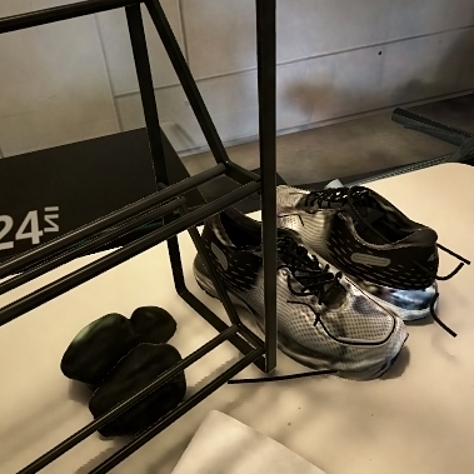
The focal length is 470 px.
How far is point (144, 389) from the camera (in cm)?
45.2
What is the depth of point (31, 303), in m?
0.276
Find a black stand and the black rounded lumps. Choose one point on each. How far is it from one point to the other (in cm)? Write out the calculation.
Black stand: pixel (268, 169), depth: about 35.5 cm
Black rounded lumps: pixel (120, 332), depth: about 51.0 cm
Offset in the image plane: about 21.5 cm
Depth offset = 51.0 - 35.5 = 15.5 cm
Total distance = sqrt(offset in the image plane^2 + depth offset^2) = sqrt(21.5^2 + 15.5^2) = 26.5 cm
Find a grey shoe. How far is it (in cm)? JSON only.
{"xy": [349, 329], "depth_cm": 49.0}
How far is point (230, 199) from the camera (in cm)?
34.9
